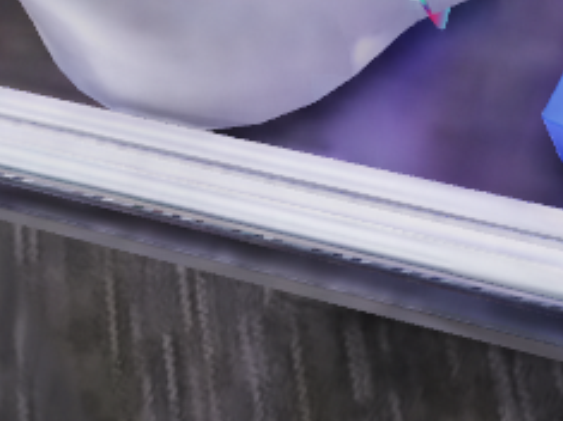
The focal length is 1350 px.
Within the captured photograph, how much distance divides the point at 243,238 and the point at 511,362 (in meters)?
0.897

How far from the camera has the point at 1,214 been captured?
47.6cm

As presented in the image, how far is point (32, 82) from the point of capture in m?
0.471

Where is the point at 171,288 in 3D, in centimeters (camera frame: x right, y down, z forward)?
(-11.1, 7.9, 142.1)

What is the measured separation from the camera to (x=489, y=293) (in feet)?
1.265

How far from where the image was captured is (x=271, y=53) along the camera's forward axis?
39.7cm

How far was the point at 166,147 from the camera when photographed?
0.416 m

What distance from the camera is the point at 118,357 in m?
1.418

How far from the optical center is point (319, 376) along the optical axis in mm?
1337

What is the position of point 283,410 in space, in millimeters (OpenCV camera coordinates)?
(4, 194, 1340)

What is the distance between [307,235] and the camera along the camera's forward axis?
0.392 metres

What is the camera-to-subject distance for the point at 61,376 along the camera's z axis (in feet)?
4.701

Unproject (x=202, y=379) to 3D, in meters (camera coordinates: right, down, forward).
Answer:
(-0.077, 0.168, 1.379)
